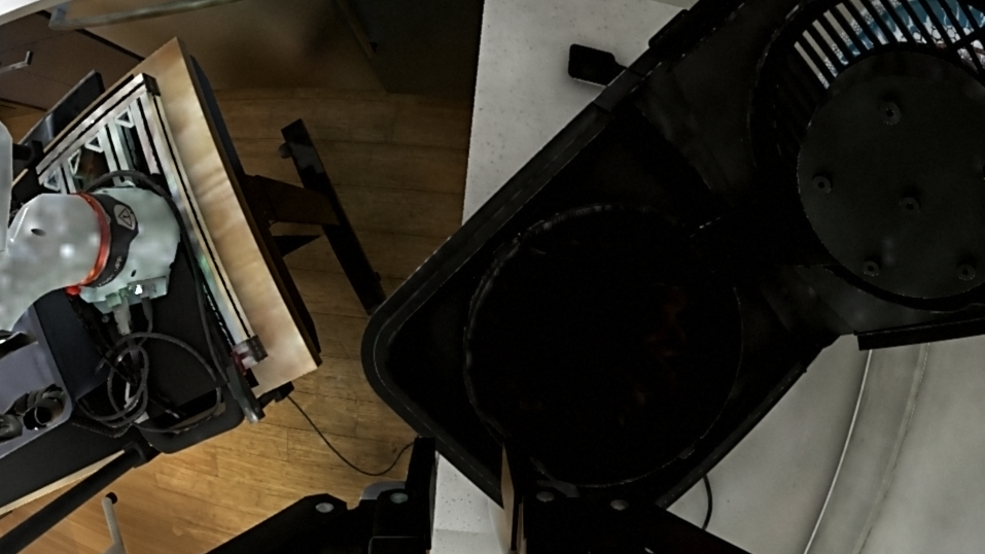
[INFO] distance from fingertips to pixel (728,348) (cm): 14.4
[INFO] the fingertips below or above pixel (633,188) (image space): below
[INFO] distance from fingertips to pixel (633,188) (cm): 14.7
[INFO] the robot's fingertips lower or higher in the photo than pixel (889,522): higher
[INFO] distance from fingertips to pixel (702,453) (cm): 12.9
